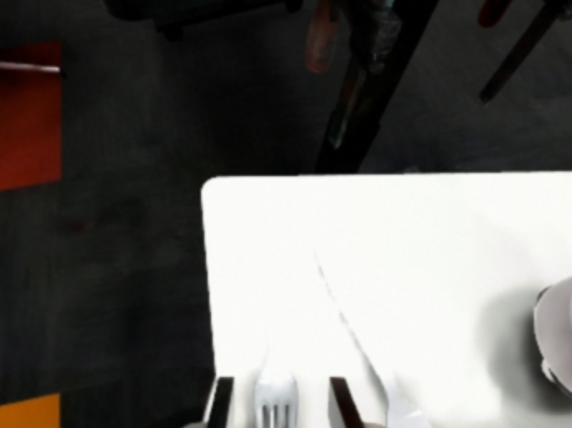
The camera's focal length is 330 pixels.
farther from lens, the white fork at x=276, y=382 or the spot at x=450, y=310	The spot at x=450, y=310.
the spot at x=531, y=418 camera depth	7.5 inches.
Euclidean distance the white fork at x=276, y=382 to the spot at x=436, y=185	7.3 inches.
